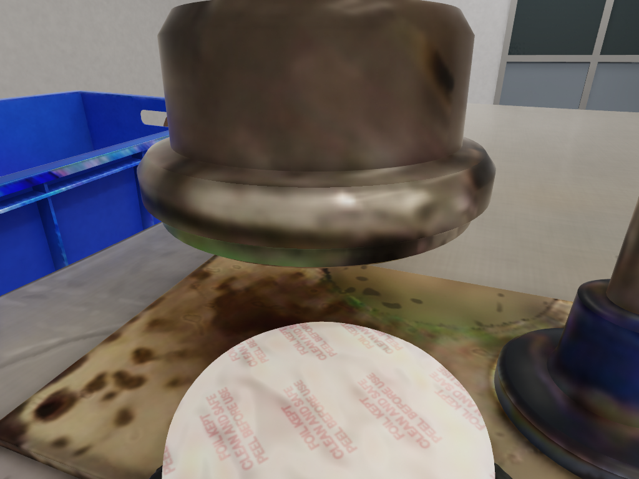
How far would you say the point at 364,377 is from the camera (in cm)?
8.8

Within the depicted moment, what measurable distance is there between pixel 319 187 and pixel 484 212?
340 mm

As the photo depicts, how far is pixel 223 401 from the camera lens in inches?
3.26

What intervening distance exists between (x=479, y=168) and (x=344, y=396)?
0.080m

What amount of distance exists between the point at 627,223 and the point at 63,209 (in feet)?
1.746

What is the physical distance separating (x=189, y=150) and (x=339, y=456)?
0.092 meters

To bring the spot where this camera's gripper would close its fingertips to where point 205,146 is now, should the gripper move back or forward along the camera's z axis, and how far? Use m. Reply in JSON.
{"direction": "forward", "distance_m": 0.022}

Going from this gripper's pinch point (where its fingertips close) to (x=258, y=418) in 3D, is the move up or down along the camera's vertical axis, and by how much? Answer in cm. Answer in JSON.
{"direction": "up", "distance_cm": 2.0}

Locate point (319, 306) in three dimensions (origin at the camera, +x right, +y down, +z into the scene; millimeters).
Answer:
(0, 38, 227)

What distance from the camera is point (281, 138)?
0.339 ft

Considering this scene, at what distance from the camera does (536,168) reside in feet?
1.858

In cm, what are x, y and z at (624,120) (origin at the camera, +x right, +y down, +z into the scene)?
(81.5, -31.9, 106.5)

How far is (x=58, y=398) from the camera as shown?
0.165m

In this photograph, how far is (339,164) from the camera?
10.6 centimetres

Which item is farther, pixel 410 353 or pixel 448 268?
pixel 448 268

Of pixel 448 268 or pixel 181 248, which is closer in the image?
pixel 448 268

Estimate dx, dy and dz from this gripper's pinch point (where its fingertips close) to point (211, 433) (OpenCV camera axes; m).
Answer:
(-0.022, -0.018, -0.015)

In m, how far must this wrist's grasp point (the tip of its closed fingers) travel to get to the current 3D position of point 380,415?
0.026

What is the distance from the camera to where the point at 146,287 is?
0.256 metres

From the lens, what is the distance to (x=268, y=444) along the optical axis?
0.242 feet

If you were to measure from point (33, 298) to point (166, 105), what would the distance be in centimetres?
18.6

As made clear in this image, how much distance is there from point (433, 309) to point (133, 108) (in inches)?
29.90

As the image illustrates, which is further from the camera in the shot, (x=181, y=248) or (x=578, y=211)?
(x=578, y=211)

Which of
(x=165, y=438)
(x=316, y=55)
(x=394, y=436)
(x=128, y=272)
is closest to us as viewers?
(x=394, y=436)

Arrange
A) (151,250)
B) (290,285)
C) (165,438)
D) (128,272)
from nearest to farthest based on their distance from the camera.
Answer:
(165,438) < (290,285) < (128,272) < (151,250)

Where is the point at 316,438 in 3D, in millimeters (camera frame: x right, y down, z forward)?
(-1, 37, 75)

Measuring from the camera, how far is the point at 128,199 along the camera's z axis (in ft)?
1.497
